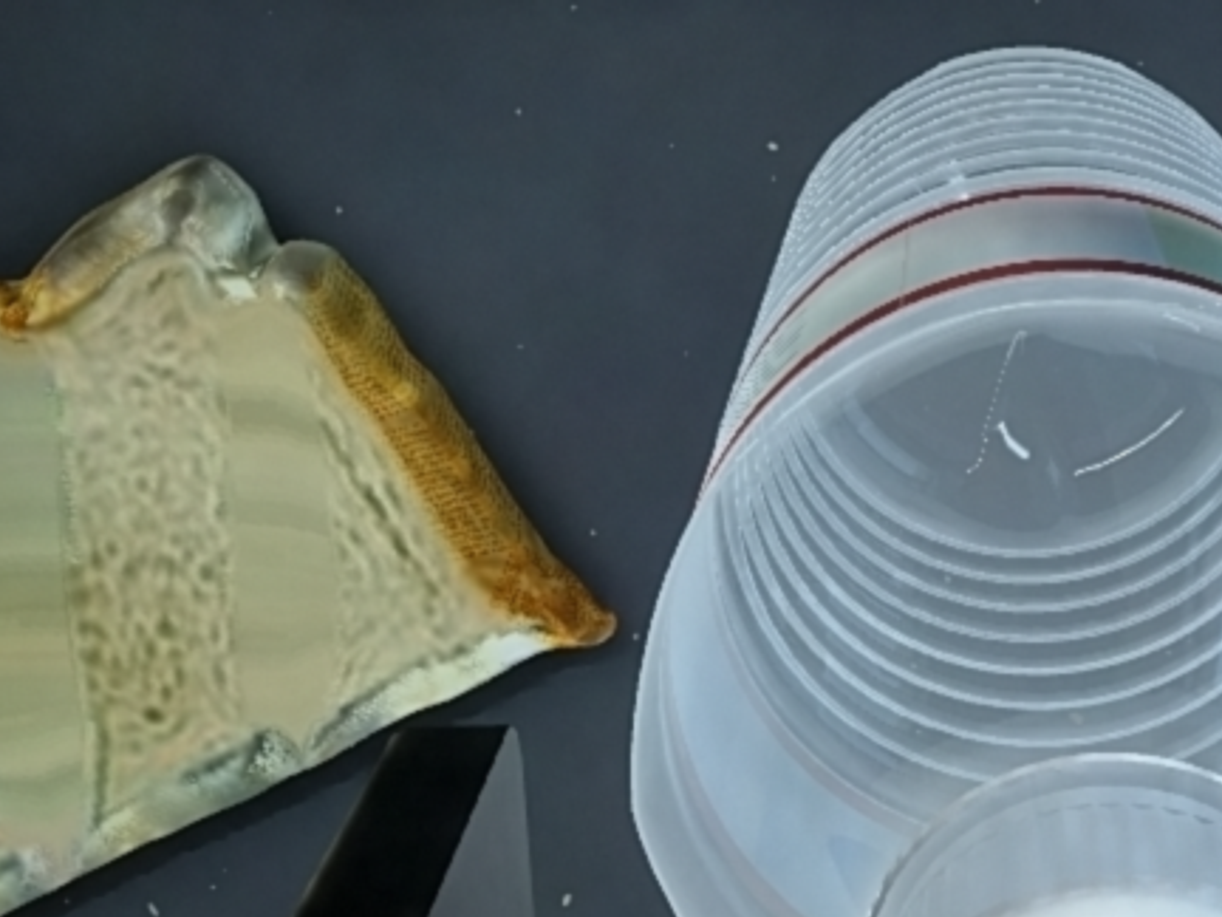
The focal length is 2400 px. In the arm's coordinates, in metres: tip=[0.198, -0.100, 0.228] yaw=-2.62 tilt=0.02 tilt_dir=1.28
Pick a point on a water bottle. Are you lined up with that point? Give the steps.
Water bottle: pixel (977, 510)
Spot straight below the gripper: (998, 228)
Error right in the picture ≈ -0.004 m
Error up in the picture ≈ 0.014 m, ignoring height (the point only appears below the landing spot because of the viewpoint)
Picture right, in the arm's axes = (cos(yaw), sin(yaw)) = (cos(-2.62), sin(-2.62)) = (-0.867, -0.498)
Picture up, in the arm's axes = (-sin(yaw), cos(yaw)) = (0.498, -0.867)
Move = error right · picture right + error up · picture up = -0.004 · (-0.867, -0.498) + 0.014 · (0.498, -0.867) = (0.010, -0.010) m
New position = tip + move = (0.198, -0.100) + (0.010, -0.010) = (0.208, -0.110) m
Distance to move = √(0.010² + (-0.010)²) = 0.014 m
Lined up (within 0.02 m)? 0.014 < 0.02, so yes
